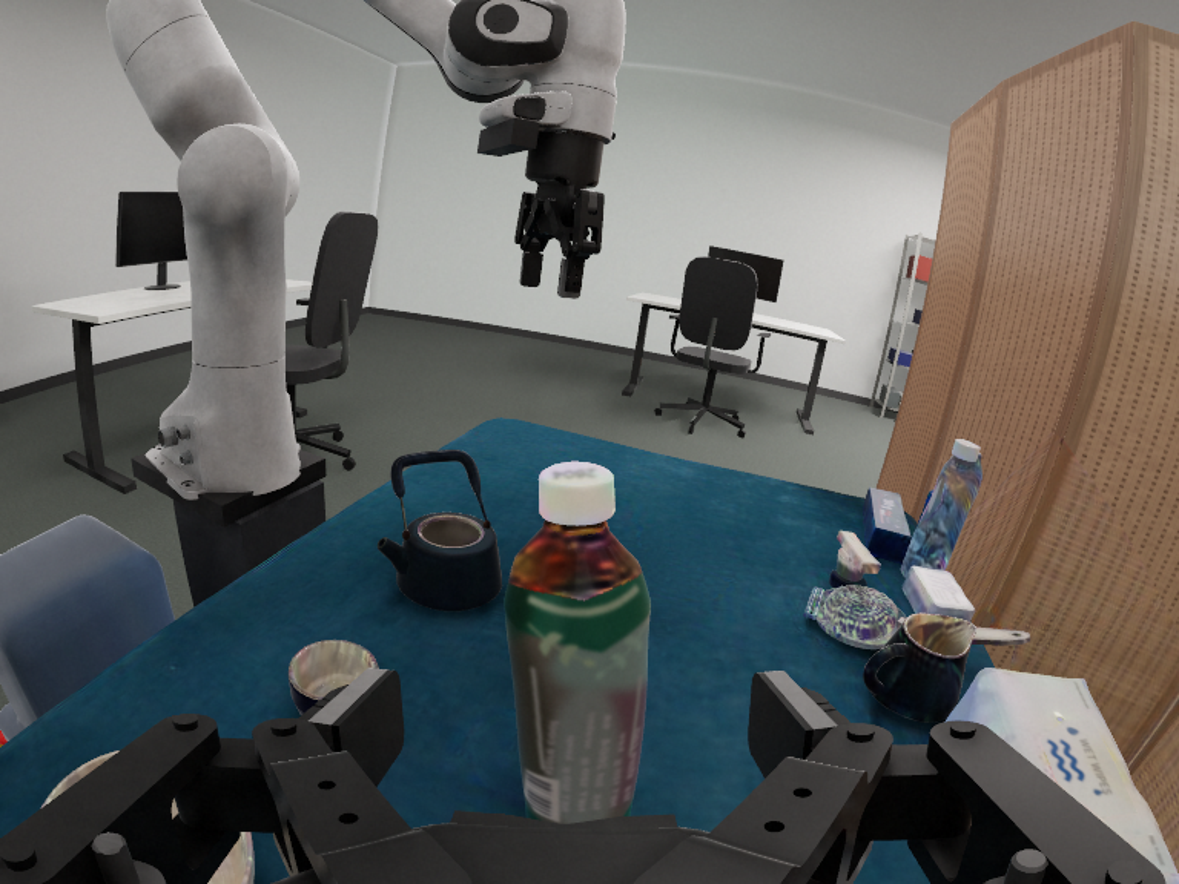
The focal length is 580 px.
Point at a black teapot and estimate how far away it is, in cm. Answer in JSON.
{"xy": [467, 556], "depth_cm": 46.6}
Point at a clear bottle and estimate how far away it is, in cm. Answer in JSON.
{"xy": [964, 490], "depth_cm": 56.6}
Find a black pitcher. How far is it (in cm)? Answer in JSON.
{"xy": [932, 679], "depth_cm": 38.1}
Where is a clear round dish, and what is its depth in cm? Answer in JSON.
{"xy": [858, 610], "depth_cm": 49.4}
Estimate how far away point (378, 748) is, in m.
0.110
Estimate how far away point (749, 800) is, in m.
0.062
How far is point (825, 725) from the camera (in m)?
0.093
